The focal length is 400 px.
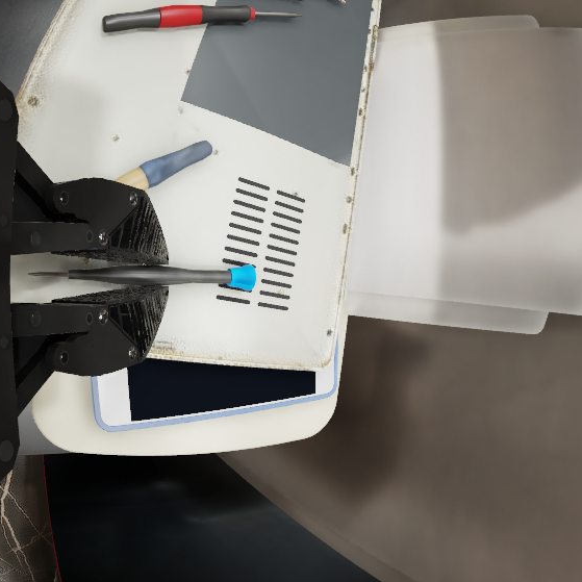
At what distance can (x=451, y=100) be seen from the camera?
0.806 feet

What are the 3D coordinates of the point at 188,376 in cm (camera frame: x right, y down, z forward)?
(-5.8, 4.8, 21.5)

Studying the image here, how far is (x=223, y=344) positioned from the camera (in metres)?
0.22

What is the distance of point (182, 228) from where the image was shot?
209 mm

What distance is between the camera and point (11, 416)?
2.55 inches

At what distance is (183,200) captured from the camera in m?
0.21

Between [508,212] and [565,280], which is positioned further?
[508,212]

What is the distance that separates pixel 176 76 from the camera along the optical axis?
0.20 m

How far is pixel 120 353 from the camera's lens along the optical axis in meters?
0.13

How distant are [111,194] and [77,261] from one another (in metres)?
0.07

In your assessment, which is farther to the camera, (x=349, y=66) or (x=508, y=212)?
(x=349, y=66)

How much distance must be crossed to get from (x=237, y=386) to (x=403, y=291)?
4.91 inches

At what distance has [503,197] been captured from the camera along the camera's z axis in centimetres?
22.3

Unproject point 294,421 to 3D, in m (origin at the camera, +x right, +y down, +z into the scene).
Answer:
(0.001, 0.090, 0.264)

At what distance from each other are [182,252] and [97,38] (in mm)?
135

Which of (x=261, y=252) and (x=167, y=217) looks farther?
(x=261, y=252)

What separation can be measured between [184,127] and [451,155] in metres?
0.17
